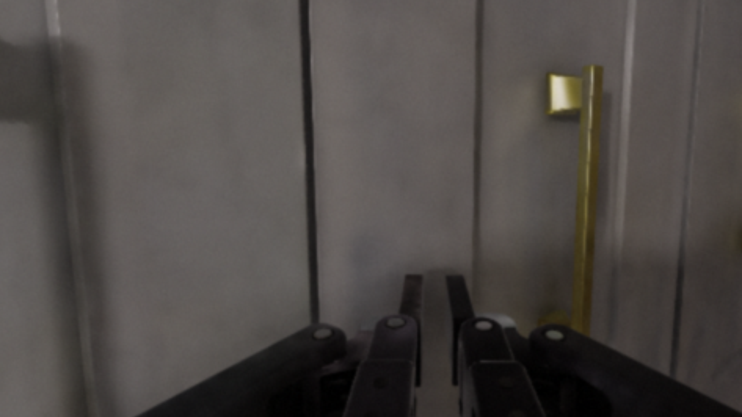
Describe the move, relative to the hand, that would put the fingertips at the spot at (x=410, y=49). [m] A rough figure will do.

left by 0.01 m, then up by 0.10 m, then forward by 0.01 m

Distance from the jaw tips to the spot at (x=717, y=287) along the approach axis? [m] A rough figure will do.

0.19 m

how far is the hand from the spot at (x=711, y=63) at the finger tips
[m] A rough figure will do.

0.29 m

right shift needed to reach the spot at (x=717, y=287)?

yep

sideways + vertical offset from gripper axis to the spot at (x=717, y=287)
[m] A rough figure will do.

right by 0.25 m, then down by 0.07 m

